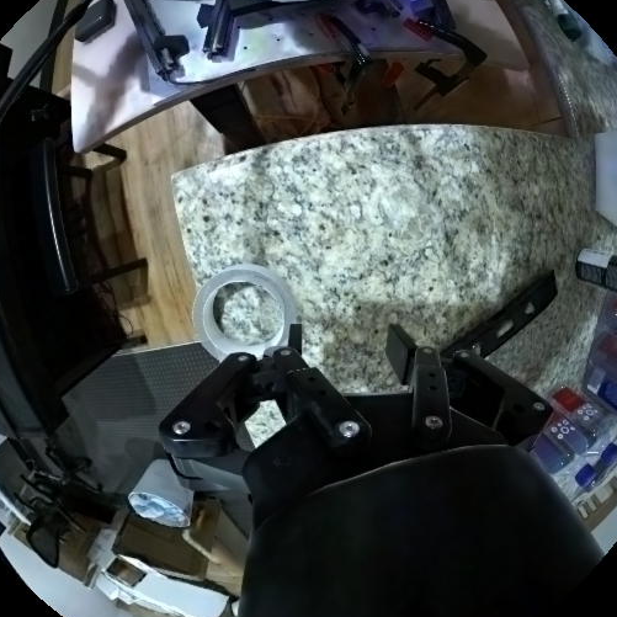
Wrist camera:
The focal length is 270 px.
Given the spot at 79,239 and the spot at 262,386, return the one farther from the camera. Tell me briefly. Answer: That's the spot at 79,239.
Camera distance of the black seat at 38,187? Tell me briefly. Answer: Approximately 54.1 cm.
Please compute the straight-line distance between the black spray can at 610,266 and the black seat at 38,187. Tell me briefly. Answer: 141.1 cm or so.
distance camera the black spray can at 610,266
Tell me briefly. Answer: Around 19.8 cm.
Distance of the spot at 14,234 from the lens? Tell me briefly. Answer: It's about 66.0 cm away.
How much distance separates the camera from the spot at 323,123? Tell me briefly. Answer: 92.8 cm, roughly.
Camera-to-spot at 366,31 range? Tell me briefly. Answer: 20.4 cm from the camera.
